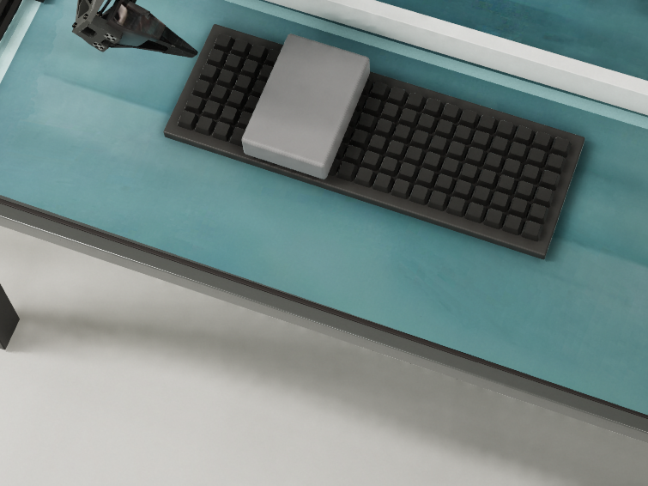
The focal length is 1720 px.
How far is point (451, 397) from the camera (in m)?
2.348
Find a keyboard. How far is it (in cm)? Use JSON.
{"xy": [406, 147], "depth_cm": 170.6}
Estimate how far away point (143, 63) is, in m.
1.786
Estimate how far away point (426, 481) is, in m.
2.292
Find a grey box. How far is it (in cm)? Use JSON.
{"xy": [309, 107], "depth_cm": 169.0}
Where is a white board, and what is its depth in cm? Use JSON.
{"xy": [475, 47], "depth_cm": 173.6}
